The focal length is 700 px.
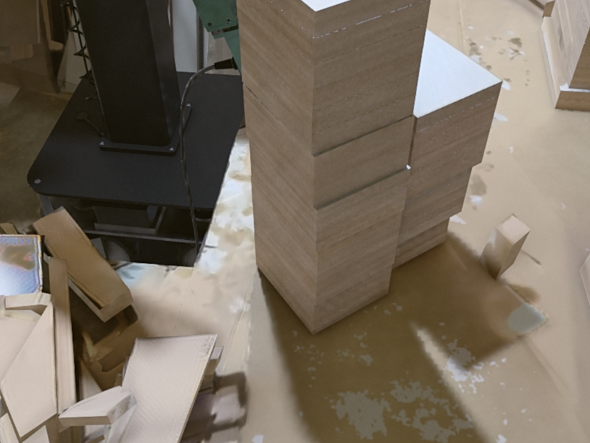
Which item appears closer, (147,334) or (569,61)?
(147,334)

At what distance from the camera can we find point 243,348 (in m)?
0.756

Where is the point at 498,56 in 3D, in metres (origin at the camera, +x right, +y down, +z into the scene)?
(0.326, -0.263, 1.138)

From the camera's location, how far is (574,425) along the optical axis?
69.6 centimetres

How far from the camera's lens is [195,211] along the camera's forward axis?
154.9cm

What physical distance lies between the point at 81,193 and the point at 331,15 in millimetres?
1072

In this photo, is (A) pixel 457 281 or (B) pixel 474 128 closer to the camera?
(B) pixel 474 128

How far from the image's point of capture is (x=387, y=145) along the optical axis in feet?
2.027

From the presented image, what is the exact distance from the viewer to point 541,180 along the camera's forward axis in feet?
3.079

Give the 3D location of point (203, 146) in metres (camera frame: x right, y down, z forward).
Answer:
(-0.204, -0.166, 1.553)

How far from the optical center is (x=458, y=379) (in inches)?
28.77

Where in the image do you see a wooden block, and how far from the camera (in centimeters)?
(97,282), 75.9 centimeters

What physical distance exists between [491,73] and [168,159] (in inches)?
37.82

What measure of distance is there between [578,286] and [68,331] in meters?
0.564

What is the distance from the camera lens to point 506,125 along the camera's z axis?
1018mm

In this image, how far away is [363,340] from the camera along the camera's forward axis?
0.764 metres

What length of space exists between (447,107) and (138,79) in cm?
90.6

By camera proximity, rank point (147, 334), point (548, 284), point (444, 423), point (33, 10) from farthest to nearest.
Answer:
point (33, 10), point (548, 284), point (147, 334), point (444, 423)
